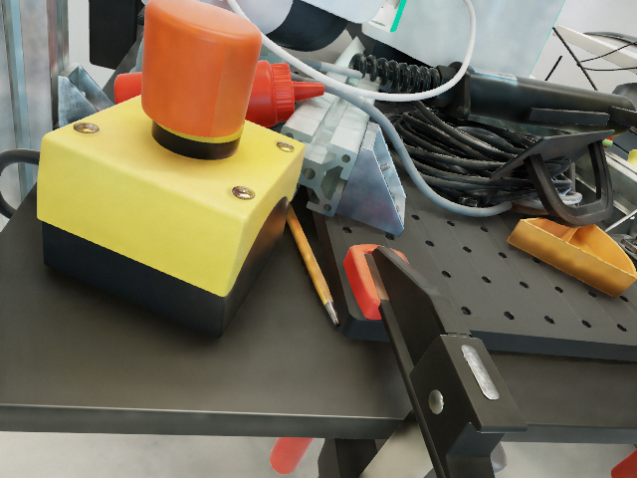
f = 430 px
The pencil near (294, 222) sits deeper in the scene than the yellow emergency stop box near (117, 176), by 0.095 metres.
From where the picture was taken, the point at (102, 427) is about 0.139 metres away.
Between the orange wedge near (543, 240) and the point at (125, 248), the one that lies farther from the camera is the orange wedge near (543, 240).
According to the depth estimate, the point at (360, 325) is 0.182 metres from the camera.
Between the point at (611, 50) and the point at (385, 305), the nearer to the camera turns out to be the point at (385, 305).
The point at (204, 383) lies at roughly 0.150 metres from the camera.
